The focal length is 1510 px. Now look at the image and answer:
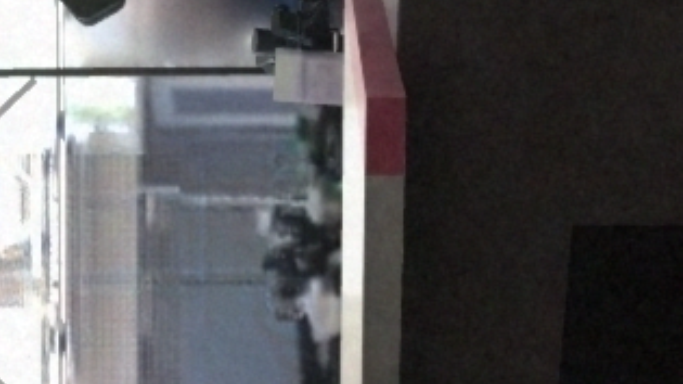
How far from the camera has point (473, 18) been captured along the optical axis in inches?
8.08

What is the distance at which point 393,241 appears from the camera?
0.628 ft

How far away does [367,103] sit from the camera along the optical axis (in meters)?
0.186

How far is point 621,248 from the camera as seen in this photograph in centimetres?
22.0

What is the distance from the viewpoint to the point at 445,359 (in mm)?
227

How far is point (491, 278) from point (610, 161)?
2.4 cm

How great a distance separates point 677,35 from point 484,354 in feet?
0.181

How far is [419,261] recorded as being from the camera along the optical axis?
0.220 meters

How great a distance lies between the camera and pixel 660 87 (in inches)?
8.26

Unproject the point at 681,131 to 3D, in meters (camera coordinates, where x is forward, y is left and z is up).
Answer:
(0.213, -0.048, 0.008)

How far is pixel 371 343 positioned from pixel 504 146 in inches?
1.44

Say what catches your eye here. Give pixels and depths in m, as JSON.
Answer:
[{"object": "grey box", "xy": [378, 111], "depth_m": 0.186}]

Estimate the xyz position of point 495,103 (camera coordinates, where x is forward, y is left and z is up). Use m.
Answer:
(0.210, -0.021, 0.012)

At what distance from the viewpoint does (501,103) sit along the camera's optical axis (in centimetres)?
21.0
